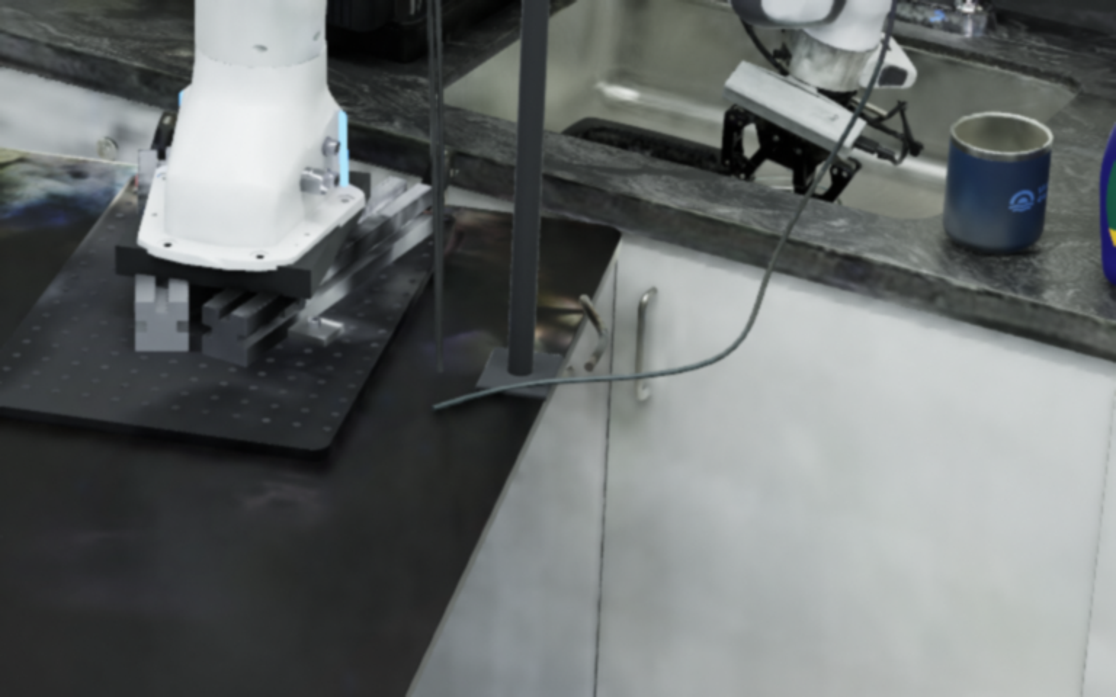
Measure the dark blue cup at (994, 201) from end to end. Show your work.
True size ≈ 13.0 cm
Edge pixels: (989, 252), (1003, 113)
Size in pixels = √((1003 - 989)² + (252 - 113)²) = 140 px
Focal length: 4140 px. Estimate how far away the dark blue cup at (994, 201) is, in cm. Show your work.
Depth = focal length · true size / size in pixels = 4140 · 13.0 / 140 = 384.4 cm
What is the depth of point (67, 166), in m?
3.78
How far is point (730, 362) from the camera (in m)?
3.74
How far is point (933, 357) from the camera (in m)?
3.64
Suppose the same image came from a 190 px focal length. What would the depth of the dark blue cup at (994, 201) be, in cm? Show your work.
Depth = focal length · true size / size in pixels = 190 · 13.0 / 140 = 17.6 cm
